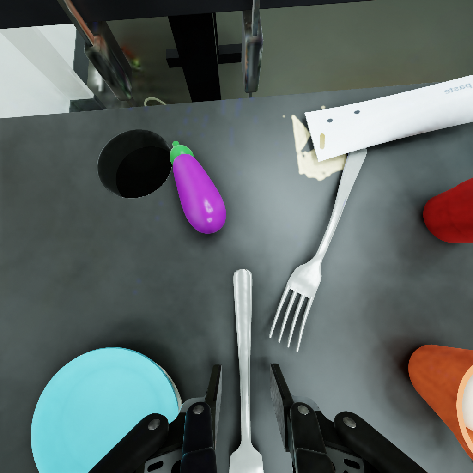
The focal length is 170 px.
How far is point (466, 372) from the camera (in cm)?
9.3
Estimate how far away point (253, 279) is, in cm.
14.2
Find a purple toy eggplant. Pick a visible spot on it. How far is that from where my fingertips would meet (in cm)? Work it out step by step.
Where the fingertips would meet: at (245, 376), depth ≈ 12.2 cm
Purple toy eggplant: at (203, 207), depth ≈ 11.8 cm
Ahead = object depth − fingertip depth = 11.8 − 12.2 = -0.4 cm
Right of the fingertips ≈ -3.0 cm
Down from the fingertips ≈ -12.4 cm
Distance = √(ahead² + right² + down²) = √((-0.4)² + (-3.0)² + (-12.4)²) = 12.8 cm
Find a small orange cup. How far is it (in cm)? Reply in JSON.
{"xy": [441, 377], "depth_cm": 10.2}
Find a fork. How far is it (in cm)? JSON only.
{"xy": [240, 464], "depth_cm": 11.9}
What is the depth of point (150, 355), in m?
0.134
